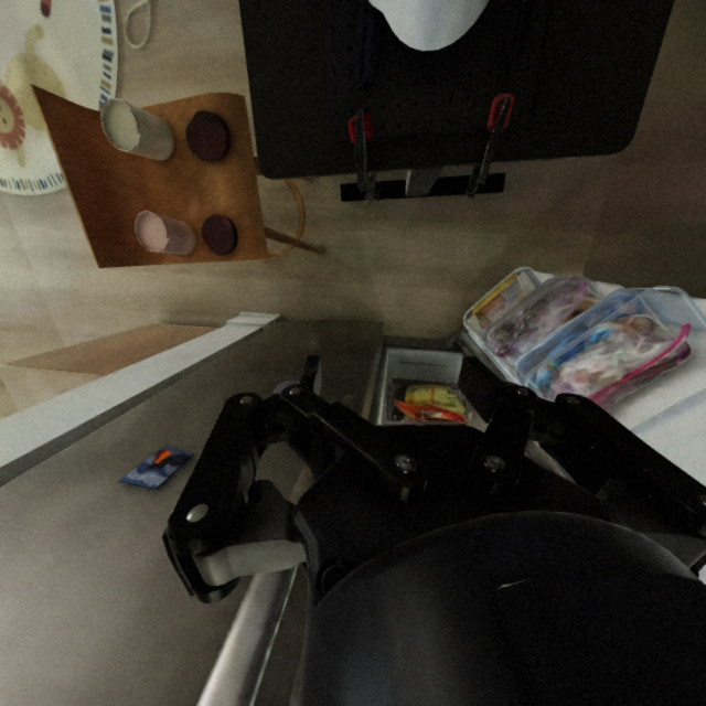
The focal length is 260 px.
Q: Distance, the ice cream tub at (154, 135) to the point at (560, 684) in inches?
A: 34.6 in.
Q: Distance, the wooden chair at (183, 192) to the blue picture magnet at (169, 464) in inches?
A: 26.1 in.
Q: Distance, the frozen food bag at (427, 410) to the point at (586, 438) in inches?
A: 33.6 in.
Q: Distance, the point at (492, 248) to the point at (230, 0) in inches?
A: 53.7 in.
